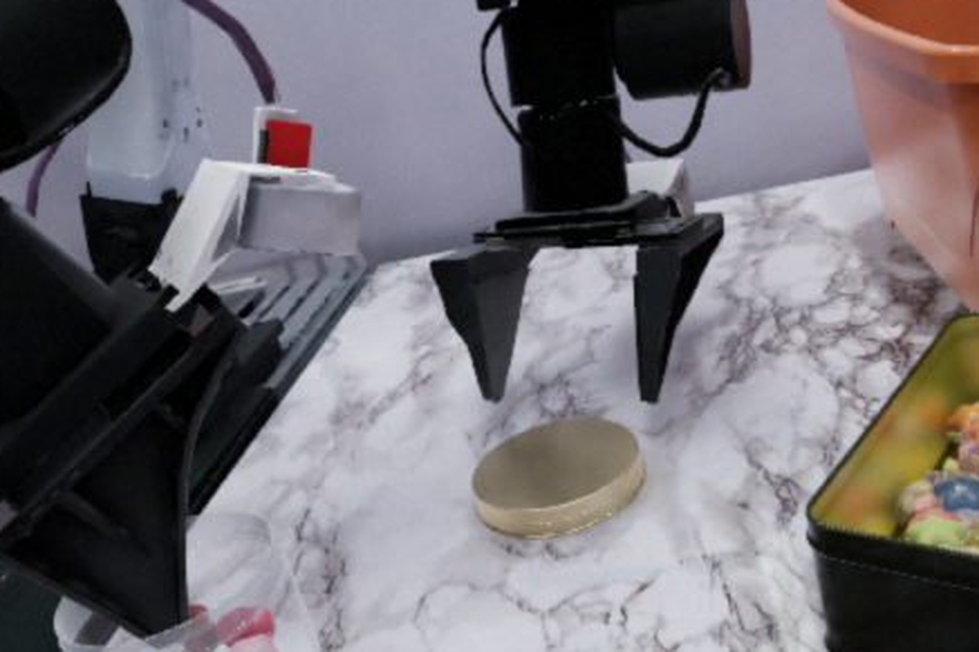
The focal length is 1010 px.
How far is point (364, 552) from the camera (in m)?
0.475
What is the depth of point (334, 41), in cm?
90.5
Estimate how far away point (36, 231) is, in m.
0.327
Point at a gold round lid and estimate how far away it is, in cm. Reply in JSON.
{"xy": [581, 482], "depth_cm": 46.2}
